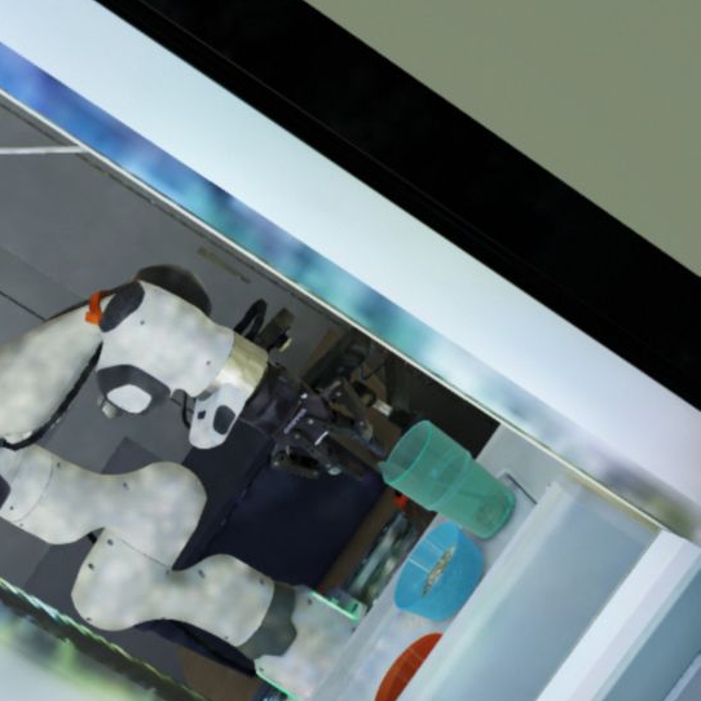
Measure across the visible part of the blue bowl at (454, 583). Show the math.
True span ≈ 10.8 cm
Opposite edges: (414, 614), (466, 535)
Span in pixels = √((466 − 414)² + (614 − 535)²) = 95 px
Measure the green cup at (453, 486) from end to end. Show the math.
True span ≈ 15.6 cm
Opposite edges: (397, 443), (503, 525)
Span in pixels = √((503 − 397)² + (525 − 443)²) = 134 px
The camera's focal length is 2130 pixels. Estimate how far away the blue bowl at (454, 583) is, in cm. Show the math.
Distance from the camera = focal length × true span / span in pixels = 2130 × 10.8 / 95 = 242.1 cm
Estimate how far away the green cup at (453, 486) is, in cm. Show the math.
Distance from the camera = focal length × true span / span in pixels = 2130 × 15.6 / 134 = 248.0 cm
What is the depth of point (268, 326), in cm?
243.8
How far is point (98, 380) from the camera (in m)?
2.435
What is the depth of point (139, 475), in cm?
295.9
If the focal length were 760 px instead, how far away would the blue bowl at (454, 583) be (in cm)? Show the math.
Distance from the camera = focal length × true span / span in pixels = 760 × 10.8 / 95 = 86.4 cm
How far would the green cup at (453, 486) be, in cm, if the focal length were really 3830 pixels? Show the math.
Distance from the camera = focal length × true span / span in pixels = 3830 × 15.6 / 134 = 445.9 cm
